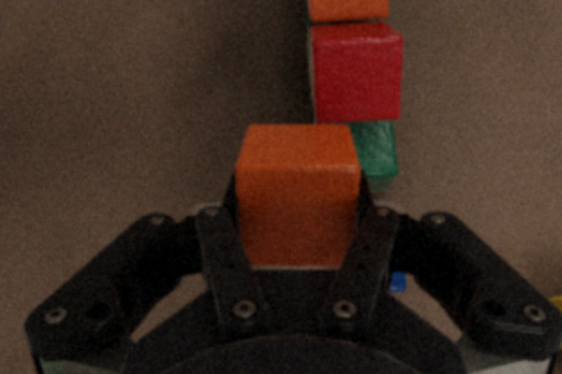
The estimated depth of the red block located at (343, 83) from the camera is 25 cm.
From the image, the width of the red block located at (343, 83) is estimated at 5 cm.
